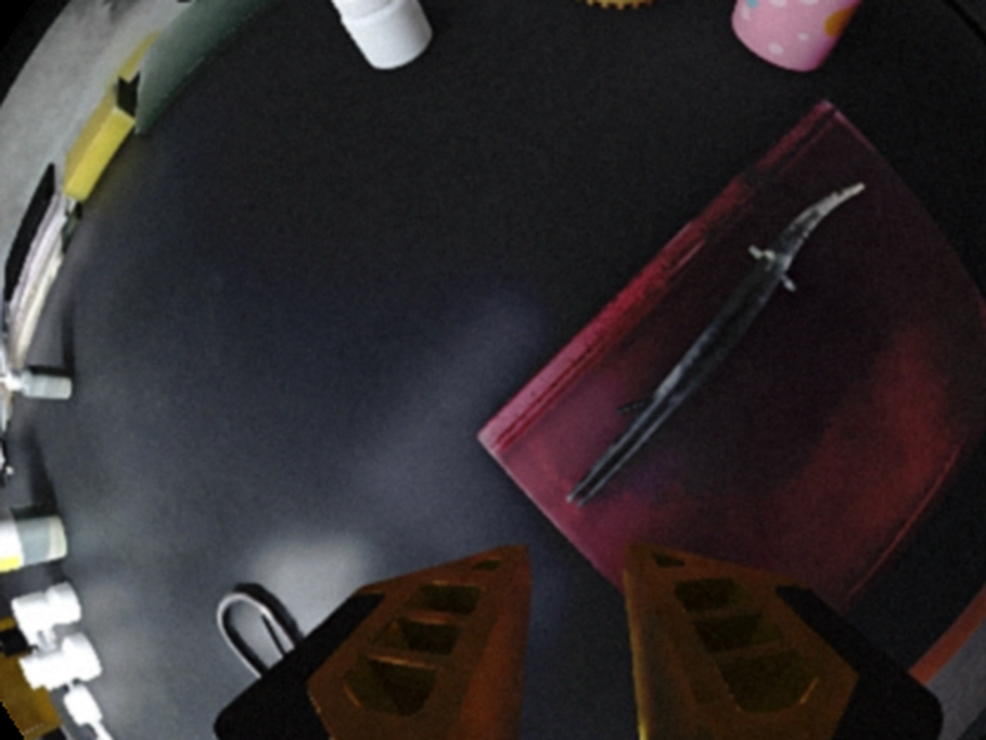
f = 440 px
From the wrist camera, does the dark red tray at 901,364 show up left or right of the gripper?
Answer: right
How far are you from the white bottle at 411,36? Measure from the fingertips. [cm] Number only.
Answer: 21.2
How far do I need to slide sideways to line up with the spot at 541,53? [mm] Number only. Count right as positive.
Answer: -14
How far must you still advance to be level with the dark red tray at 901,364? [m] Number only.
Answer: 0.055
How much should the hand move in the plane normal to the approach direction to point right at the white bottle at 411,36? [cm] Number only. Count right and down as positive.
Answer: [-7.2, -15.5]
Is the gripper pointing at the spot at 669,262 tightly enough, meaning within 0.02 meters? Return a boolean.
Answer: false
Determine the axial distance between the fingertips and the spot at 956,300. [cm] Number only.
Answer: 6.5
